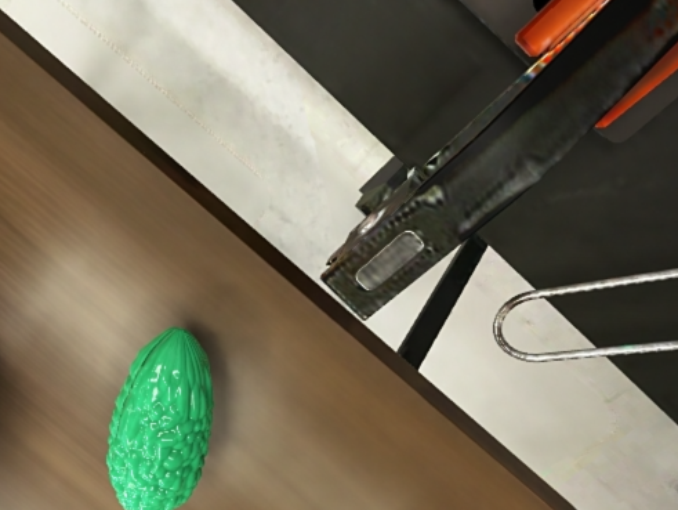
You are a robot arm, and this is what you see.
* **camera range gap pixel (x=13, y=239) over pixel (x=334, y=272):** 10.3 cm.
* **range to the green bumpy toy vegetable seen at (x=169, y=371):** 20.1 cm.
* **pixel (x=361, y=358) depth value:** 21.9 cm.
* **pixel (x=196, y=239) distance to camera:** 21.3 cm.
